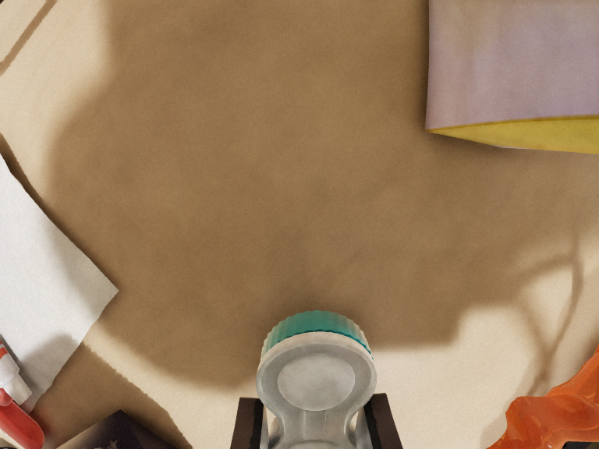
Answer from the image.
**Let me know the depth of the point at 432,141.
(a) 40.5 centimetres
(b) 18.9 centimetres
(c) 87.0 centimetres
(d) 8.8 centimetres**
d

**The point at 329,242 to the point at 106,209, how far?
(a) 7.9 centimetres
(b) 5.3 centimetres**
a

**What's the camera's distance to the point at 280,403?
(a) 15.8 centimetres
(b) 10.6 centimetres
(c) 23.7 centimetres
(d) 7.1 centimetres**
d

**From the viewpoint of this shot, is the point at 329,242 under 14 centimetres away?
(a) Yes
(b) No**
a

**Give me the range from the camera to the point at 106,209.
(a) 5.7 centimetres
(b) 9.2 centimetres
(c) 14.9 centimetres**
b

